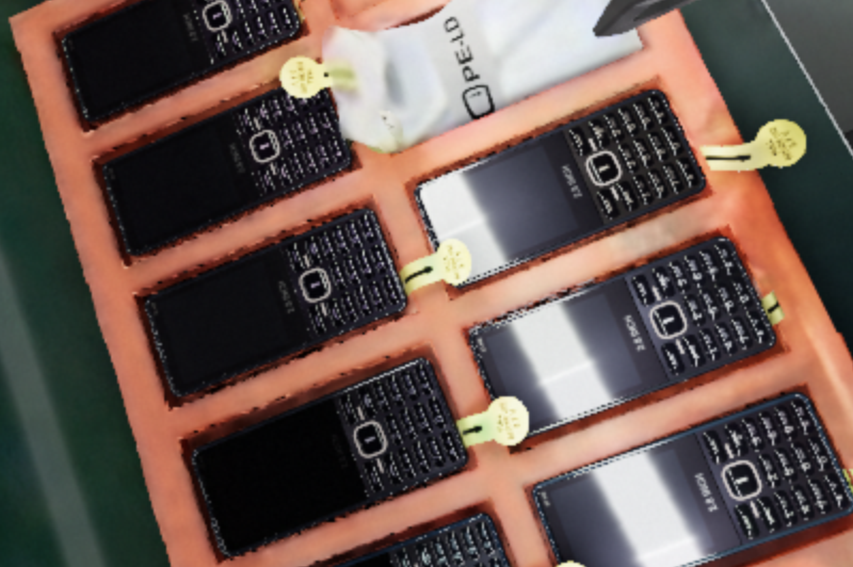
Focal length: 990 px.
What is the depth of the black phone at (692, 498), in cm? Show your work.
True size ≈ 12.6 cm
Edge pixels: (552, 548), (831, 449)
Apparent size = √((831 - 552)² + (548 - 449)²) = 296 px
Distance from the camera = focal length × true size / apparent size = 990 × 12.6 / 296 = 42.1 cm
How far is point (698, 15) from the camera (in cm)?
49.4
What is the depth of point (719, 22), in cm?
49.1
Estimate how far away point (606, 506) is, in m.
0.438
